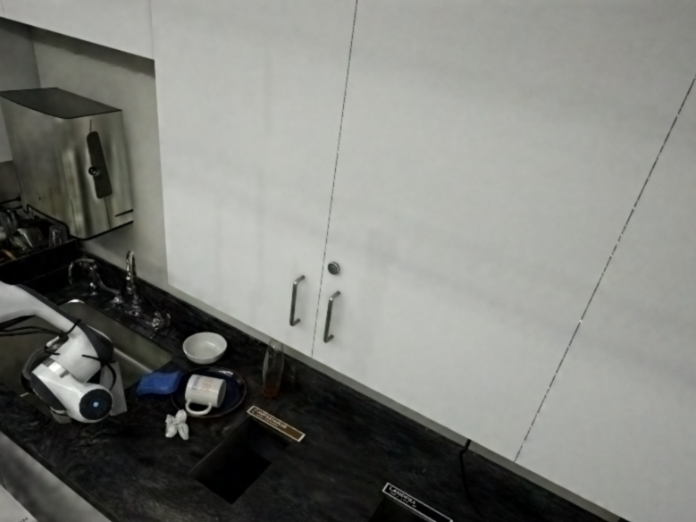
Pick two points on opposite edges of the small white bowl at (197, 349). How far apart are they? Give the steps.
Real size: about 13.5 cm
Edge pixels: (183, 348), (226, 348)
Size in the image = 226 - 183 = 43 px
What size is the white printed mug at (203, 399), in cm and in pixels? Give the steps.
Real size: about 10.9 cm
Edge pixels: (201, 415), (208, 377)
Size in the image = sqrt((208 - 201)^2 + (415 - 377)^2) = 39 px
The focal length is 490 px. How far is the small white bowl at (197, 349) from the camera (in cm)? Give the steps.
Depth = focal length * real size / size in the image = 490 * 13.5 / 43 = 153.8 cm
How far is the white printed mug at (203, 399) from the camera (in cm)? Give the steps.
Depth = focal length * real size / size in the image = 490 * 10.9 / 39 = 136.9 cm
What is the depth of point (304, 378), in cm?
152.7
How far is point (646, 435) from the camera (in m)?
0.708
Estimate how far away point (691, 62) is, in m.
0.522
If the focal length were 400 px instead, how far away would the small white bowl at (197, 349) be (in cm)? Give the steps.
Depth = focal length * real size / size in the image = 400 * 13.5 / 43 = 125.6 cm
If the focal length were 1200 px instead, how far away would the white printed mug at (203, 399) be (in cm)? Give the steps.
Depth = focal length * real size / size in the image = 1200 * 10.9 / 39 = 335.4 cm
